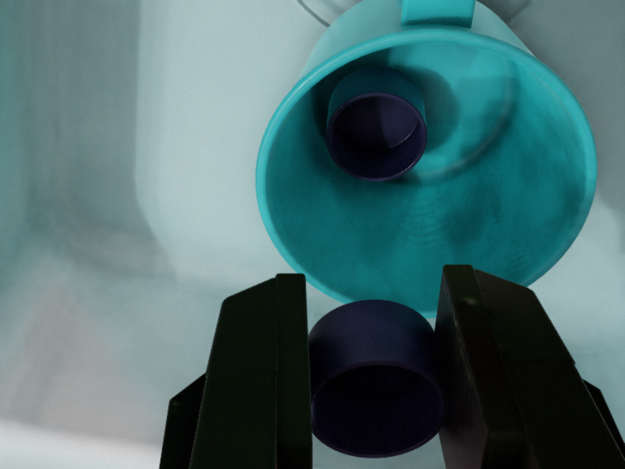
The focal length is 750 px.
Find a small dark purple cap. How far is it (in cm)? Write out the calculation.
Position in the image: (365, 390)
Endpoints: (375, 299), (381, 457)
Size in pixels = √((381 − 375)² + (457 − 299)²) = 158 px
Actual size ≈ 2.6 cm
Depth = focal length × actual size / size in pixels = 750 × 2.6 / 158 = 12.3 cm
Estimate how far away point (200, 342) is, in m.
0.191
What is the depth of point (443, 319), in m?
0.116
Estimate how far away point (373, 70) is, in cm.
16.6
